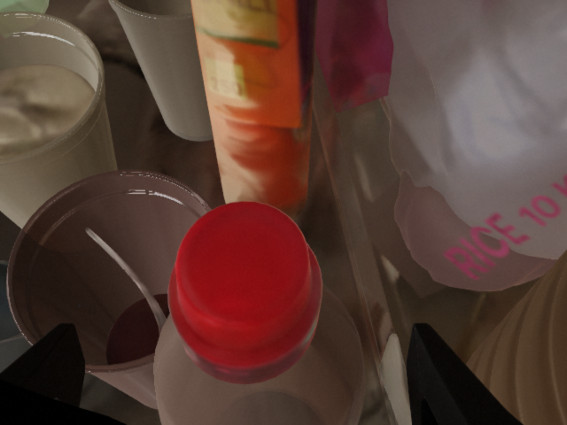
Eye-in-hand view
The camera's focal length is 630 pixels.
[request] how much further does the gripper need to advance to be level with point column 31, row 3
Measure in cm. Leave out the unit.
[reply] 34.1
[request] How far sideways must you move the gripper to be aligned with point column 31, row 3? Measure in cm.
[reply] left: 16.5
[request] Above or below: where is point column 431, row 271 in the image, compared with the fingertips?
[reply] above
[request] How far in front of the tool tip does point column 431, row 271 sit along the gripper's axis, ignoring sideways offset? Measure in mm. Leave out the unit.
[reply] 283
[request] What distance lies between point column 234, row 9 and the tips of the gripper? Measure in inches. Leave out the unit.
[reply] 6.7
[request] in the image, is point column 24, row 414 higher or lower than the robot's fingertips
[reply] lower
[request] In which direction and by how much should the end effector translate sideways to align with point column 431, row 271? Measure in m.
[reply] right: 0.125
